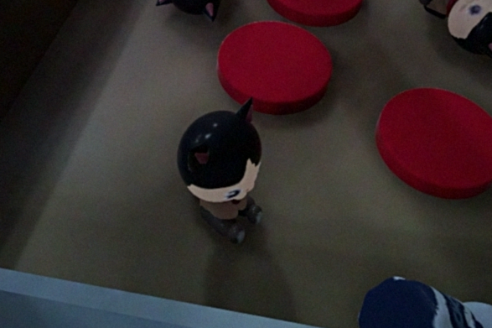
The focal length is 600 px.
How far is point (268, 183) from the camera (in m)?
0.204
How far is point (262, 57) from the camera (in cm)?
23.5
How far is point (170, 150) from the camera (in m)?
0.211
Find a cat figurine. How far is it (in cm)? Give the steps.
Location: (216, 143)
Endpoints: (183, 181), (259, 167)
Apparent span = sqrt((259 - 183)^2 + (181 - 167)^2) = 77 px
Actual span ≈ 2.2 cm
Depth = focal length * actual span / apparent span = 600 * 2.2 / 77 = 17.1 cm
